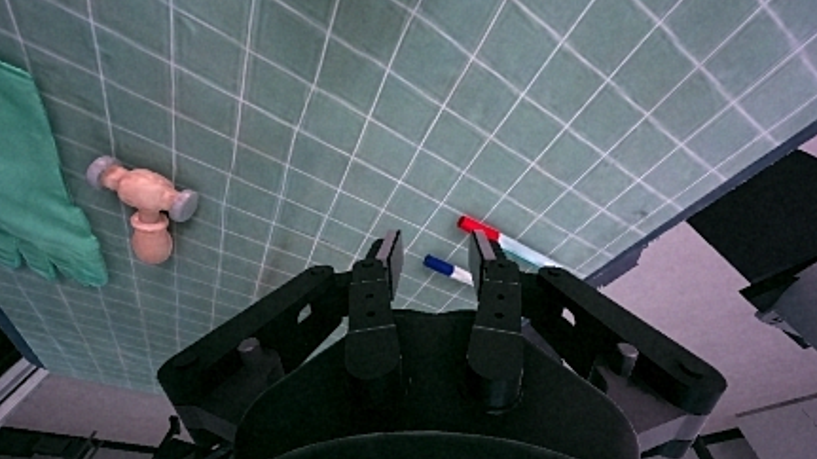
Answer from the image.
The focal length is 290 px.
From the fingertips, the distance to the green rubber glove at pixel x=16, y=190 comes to 426 millimetres.
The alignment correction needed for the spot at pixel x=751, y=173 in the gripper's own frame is 286 millimetres right and 18 millimetres up.
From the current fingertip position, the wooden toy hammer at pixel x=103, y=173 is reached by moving 289 millimetres left, 20 millimetres up and 104 millimetres forward.
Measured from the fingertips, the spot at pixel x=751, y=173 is 315 millimetres away.
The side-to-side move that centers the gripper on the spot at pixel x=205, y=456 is 278 millimetres left.
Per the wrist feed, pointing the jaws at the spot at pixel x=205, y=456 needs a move down.
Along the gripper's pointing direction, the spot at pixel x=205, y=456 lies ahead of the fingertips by 60 millimetres.
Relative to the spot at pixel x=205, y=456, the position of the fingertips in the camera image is higher.
